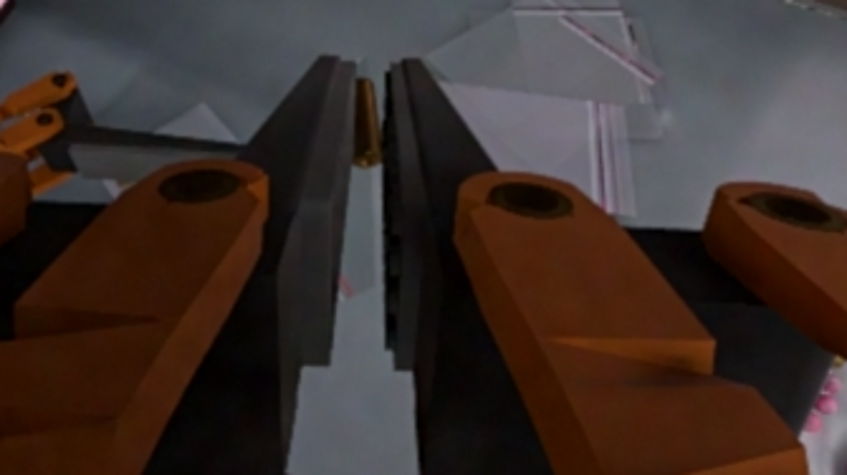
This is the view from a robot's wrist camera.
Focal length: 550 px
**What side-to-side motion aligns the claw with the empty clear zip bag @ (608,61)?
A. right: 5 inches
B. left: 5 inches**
A

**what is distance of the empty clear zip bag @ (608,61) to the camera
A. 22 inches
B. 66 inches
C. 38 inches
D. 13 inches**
D

